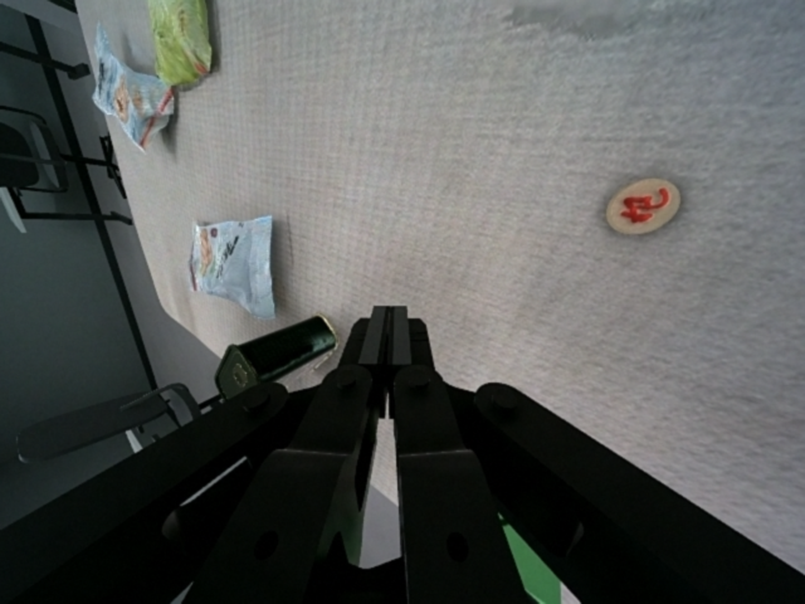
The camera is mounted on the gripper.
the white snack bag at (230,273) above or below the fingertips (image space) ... above
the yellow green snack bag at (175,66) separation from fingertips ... 0.40 m
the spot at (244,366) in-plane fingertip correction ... 0.13 m to the left; 0.08 m down
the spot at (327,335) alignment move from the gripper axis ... 0.08 m to the left; 0.09 m down
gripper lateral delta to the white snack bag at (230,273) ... 0.19 m to the left
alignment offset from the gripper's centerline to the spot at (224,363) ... 0.16 m to the left; 0.09 m down
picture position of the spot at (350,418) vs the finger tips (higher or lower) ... lower
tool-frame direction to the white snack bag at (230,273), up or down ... down
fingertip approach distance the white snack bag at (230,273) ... 0.17 m
